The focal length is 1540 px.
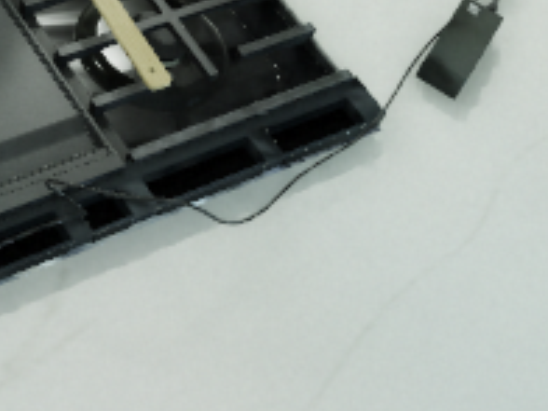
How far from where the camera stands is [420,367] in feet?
4.301

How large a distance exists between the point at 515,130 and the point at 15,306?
549 mm

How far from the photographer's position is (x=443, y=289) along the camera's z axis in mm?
1367

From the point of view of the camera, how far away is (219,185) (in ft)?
4.349

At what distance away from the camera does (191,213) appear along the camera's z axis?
132.7 cm

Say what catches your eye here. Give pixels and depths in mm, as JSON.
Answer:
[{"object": "stovetop grate", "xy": [177, 32], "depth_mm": 1400}]

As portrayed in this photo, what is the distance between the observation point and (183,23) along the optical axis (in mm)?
1463

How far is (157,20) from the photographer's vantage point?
140.0 cm

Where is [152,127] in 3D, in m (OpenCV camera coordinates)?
(-0.110, -0.071, 1.392)

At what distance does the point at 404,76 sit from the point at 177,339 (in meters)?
0.378

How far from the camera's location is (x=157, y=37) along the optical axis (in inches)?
56.20

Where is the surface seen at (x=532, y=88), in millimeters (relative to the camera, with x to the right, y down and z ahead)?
(261, -119, 1551)

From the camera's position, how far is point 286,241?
134.2cm
